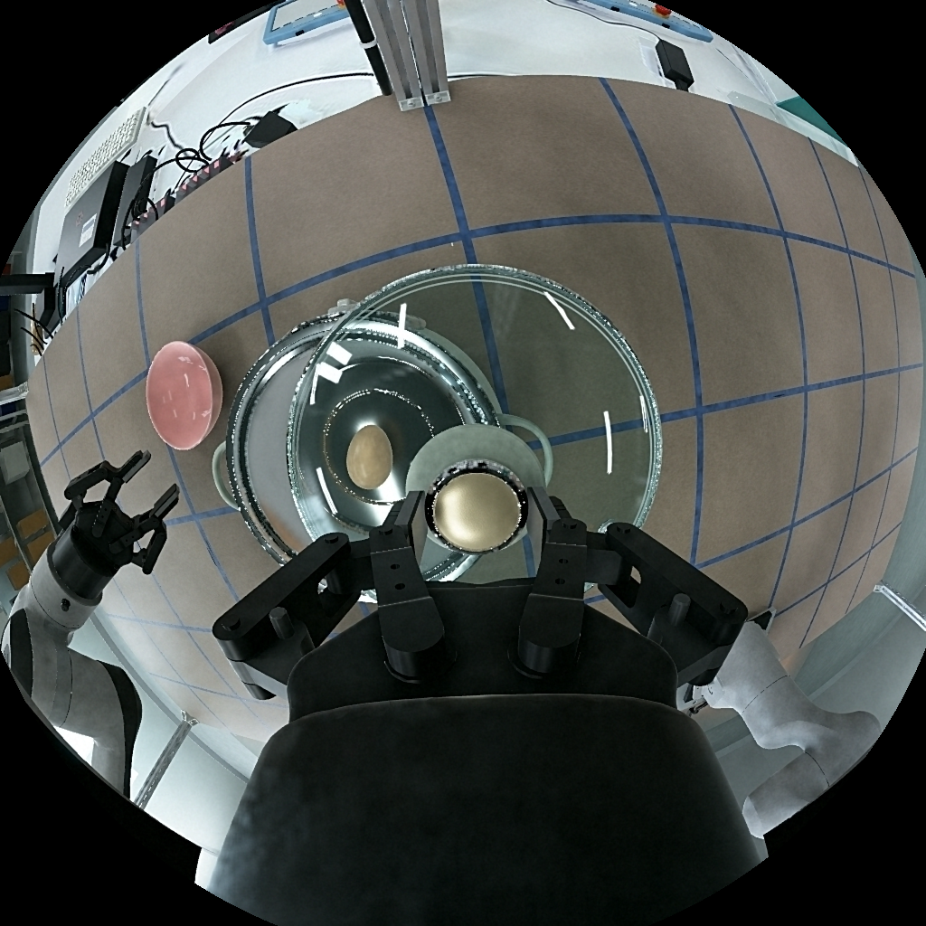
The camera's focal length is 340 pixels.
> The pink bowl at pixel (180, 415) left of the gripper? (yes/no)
yes
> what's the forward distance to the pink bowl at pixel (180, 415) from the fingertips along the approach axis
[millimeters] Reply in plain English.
To be level with the pink bowl at pixel (180, 415), the gripper must still advance 203 millimeters.
